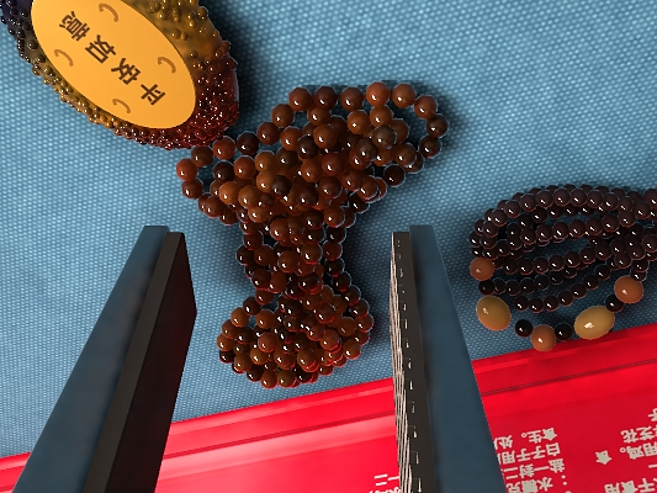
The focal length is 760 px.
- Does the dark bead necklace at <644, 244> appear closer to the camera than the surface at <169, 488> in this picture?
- yep
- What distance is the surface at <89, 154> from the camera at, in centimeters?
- The camera is 13.9 cm from the surface at <89, 154>.
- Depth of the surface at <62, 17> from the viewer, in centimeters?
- Looks like 11.3 cm.
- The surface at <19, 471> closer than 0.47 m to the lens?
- yep
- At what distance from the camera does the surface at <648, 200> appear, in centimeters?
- About 13.6 cm from the camera.
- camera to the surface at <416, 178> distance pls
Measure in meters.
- About 0.140 m.
